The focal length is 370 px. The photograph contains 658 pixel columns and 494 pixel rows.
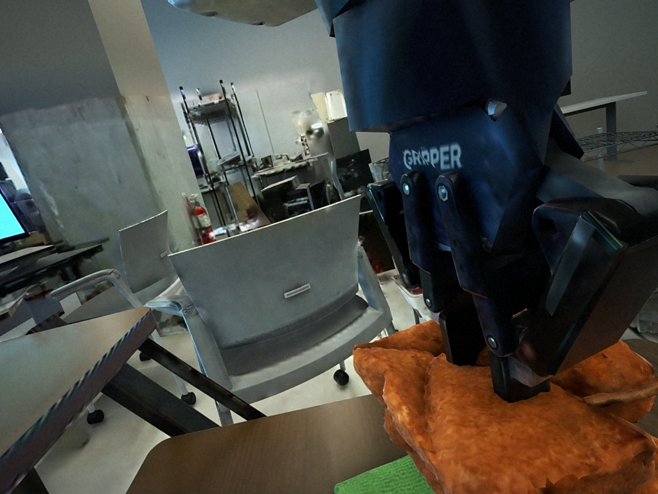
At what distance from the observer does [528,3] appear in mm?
93

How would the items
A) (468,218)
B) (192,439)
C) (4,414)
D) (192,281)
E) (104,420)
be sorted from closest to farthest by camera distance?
(468,218) → (4,414) → (192,439) → (192,281) → (104,420)

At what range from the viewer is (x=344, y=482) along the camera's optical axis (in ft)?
0.760

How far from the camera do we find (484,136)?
105 mm

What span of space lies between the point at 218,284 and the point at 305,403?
83.2 centimetres

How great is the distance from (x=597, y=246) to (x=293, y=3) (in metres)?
0.145

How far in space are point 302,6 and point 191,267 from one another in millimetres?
666

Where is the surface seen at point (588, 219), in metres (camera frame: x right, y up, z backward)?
(0.056, 0.006, -0.079)

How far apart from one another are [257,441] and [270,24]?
0.300 meters

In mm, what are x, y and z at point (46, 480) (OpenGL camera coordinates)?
(-1030, -852, -1334)

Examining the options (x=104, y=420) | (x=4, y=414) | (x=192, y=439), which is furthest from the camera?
(x=104, y=420)

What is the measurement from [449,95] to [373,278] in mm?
937

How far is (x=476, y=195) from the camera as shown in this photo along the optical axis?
0.383 feet

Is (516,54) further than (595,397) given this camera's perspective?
No

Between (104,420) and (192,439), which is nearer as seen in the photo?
(192,439)

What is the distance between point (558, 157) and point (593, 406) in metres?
0.102

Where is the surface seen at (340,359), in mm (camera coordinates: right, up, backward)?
(27, -275, -891)

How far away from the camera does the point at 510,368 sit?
0.447 feet

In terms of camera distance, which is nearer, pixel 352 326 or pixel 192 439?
pixel 192 439

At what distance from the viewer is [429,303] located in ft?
0.556

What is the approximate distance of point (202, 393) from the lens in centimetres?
163.4

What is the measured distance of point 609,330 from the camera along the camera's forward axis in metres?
0.103

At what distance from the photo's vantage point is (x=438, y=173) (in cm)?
13.2
